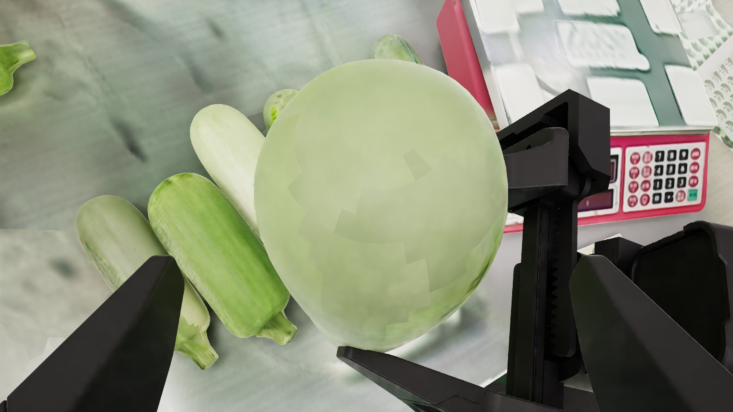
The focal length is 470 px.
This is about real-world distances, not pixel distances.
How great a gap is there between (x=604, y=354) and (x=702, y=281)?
8.4 centimetres

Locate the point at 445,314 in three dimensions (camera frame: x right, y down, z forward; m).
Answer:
(0.019, 0.026, 0.112)

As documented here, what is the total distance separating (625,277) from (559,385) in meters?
0.12

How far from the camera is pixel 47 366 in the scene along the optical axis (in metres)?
0.07

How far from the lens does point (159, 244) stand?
442mm

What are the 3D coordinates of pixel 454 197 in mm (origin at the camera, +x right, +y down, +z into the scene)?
(16, -1, 85)

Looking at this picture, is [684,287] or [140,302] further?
[684,287]

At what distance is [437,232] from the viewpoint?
0.277 ft

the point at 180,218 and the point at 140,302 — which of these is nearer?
the point at 140,302

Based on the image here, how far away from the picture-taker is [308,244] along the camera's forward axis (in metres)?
0.09

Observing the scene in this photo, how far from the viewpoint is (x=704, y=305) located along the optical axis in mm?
143

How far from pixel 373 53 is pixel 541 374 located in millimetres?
461

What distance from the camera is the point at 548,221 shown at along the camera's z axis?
0.21m

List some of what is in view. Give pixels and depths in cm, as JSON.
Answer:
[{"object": "courgette", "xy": [230, 245], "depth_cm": 42.9}]

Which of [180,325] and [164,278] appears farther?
[180,325]

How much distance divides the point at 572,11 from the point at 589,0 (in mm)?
35

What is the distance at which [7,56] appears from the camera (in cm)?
47.5

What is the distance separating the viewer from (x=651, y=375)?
75 mm
